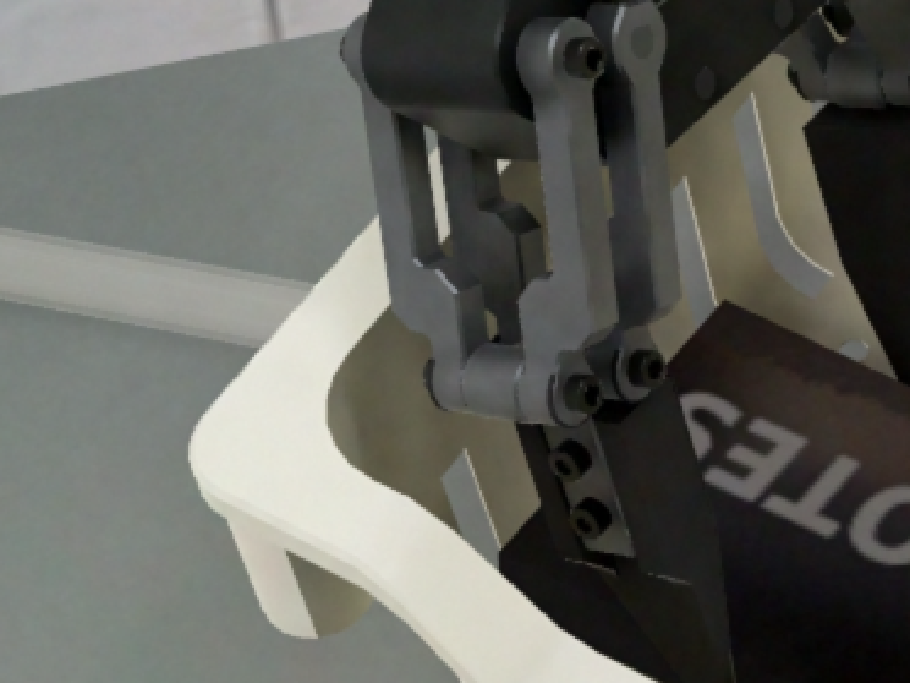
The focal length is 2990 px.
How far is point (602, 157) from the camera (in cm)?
39.2
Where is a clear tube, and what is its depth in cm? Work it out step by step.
Location: (143, 292)
Edges: (108, 320), (121, 250)
Span in the image = √((121 − 108)² + (320 − 250)²) = 71 px
Physical span ≈ 1.3 cm
Distance from the camera = focal length × physical span ÷ span in the image = 2990 × 1.3 ÷ 71 = 54.7 cm
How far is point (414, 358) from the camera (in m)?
0.442
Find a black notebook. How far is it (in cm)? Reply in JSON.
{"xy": [908, 596], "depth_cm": 44.9}
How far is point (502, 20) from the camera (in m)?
0.374
